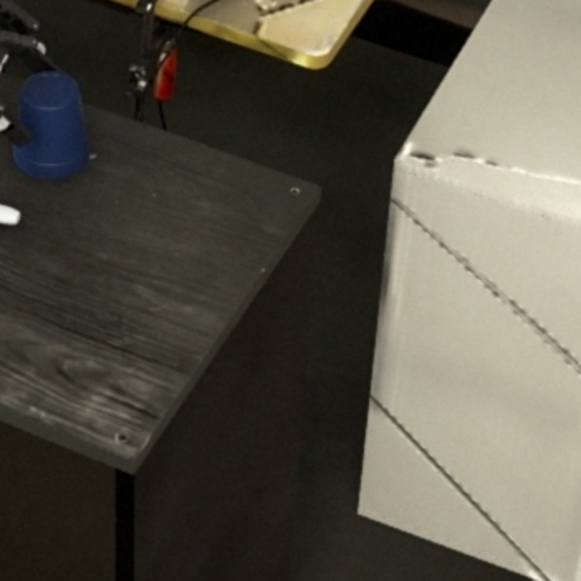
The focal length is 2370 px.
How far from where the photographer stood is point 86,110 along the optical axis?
2362 millimetres

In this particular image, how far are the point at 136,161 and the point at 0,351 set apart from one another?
11.02 inches

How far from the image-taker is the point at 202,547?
235.6 centimetres

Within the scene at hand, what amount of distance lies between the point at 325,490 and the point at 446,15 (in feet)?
2.812

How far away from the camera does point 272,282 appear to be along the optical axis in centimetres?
226.0

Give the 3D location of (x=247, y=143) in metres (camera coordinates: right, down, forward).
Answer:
(-0.063, -0.215, 3.458)

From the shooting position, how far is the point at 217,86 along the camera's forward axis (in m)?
3.541

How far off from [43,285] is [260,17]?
474mm

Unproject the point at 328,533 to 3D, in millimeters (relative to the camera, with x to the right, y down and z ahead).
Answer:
(47, 303, 2968)

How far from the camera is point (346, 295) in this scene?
325.4cm

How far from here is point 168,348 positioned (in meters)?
2.144

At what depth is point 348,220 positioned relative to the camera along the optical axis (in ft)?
11.008

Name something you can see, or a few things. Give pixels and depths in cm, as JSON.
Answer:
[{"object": "blue cup", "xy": [62, 156], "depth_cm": 227.6}]

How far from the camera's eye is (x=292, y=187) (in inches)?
90.49
